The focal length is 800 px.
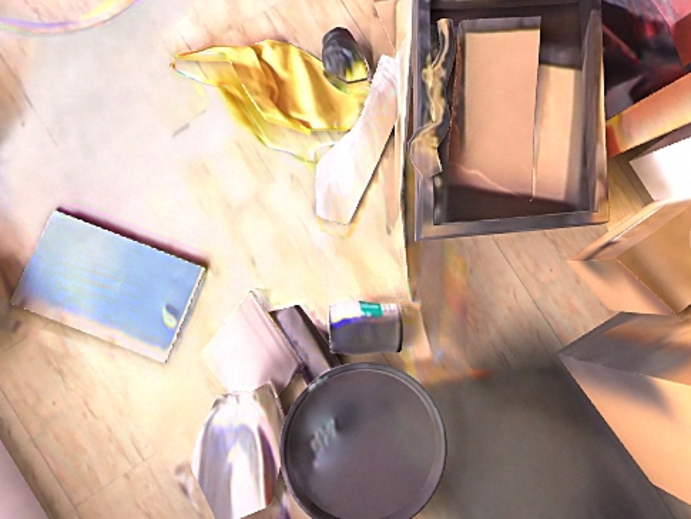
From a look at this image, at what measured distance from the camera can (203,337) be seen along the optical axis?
1.504 m

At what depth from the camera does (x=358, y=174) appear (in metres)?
1.494

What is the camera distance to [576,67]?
141.3cm

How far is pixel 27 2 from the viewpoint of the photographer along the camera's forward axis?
1.509 meters

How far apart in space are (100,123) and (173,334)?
16.36 inches

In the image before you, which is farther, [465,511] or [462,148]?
[465,511]

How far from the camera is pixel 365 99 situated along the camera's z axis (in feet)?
4.975

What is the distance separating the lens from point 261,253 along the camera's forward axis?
1.515 metres

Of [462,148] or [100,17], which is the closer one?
[462,148]

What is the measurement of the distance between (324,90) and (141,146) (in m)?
0.357

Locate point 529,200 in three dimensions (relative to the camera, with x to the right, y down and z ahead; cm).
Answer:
(33.1, -10.7, 141.4)

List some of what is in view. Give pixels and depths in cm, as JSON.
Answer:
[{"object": "blue rectangular slab", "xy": [84, 285], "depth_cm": 148.3}, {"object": "yellow cloth", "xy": [264, 67], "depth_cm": 149.4}]

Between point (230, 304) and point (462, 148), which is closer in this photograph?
point (462, 148)

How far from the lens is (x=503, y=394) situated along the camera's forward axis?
5.016 ft

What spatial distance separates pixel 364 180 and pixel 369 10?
343 mm

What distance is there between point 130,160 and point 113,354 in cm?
35.6

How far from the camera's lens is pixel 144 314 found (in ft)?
4.883

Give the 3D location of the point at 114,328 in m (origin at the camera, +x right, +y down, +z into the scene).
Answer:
(-0.413, 0.121, 1.484)
